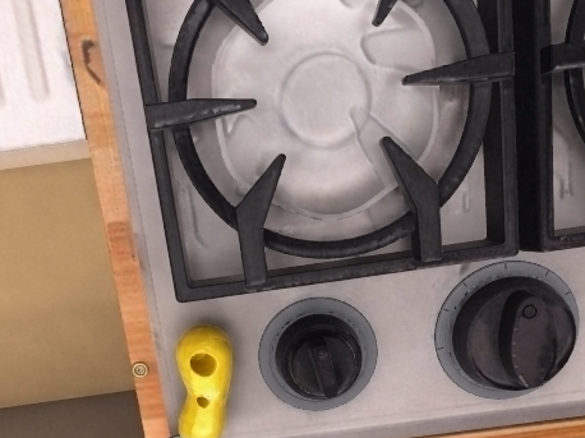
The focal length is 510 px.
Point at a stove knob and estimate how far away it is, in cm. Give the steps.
Pixel: (328, 362)
Edges: (274, 356), (362, 356)
Span in pixels = 362 − 274 = 88 px
Real span ≈ 3.6 cm
Depth = focal length × real span ÷ span in pixels = 510 × 3.6 ÷ 88 = 20.9 cm
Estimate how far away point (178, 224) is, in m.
0.20
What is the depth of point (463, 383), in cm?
22.6
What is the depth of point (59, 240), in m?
0.31
